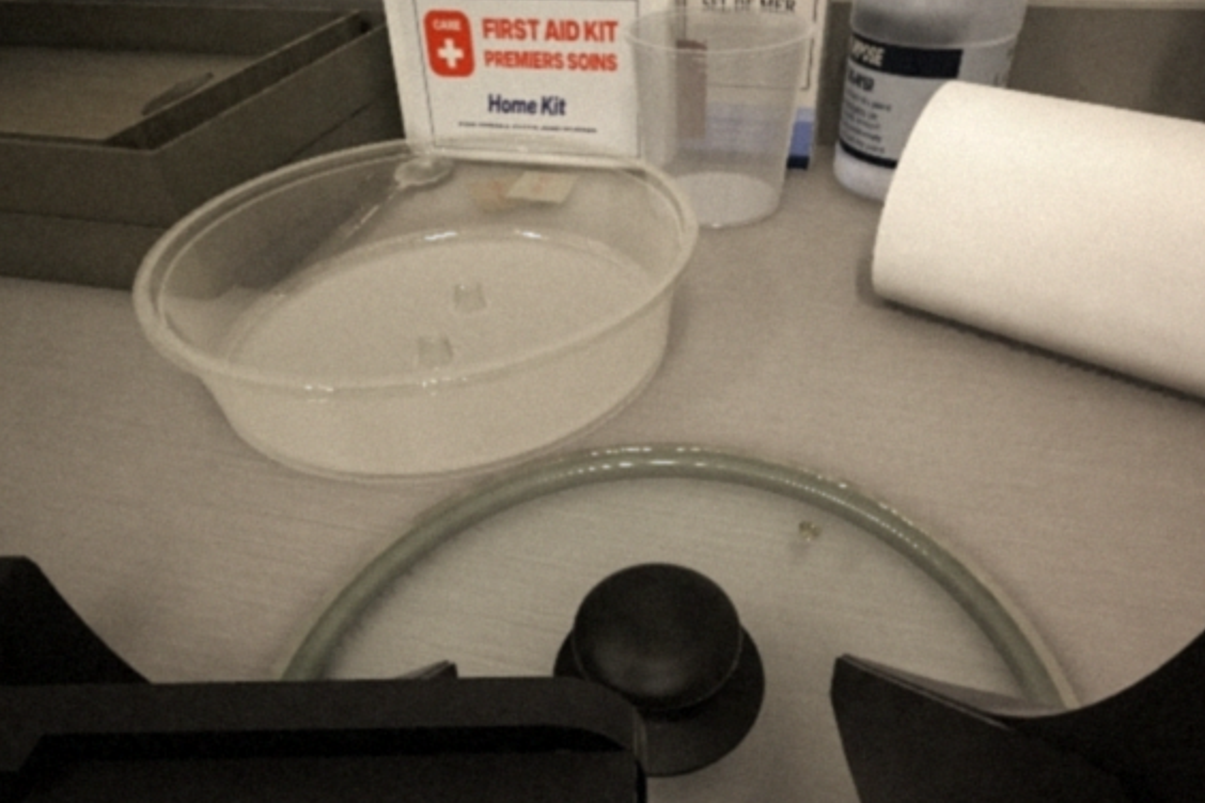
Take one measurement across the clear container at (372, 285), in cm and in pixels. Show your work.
Physical size ≈ 21.5 cm
Opposite edges: (160, 353), (691, 264)
Size in the image = sqrt((691 - 160)^2 + (353 - 264)^2) = 538 px
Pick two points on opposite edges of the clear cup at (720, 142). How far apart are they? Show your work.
Physical size ≈ 14.9 cm
Opposite edges: (720, 4), (720, 227)
Size in the image = 227 - 4 = 223 px
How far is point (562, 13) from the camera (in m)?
0.54
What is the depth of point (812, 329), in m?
0.42
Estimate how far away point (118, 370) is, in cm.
41.6
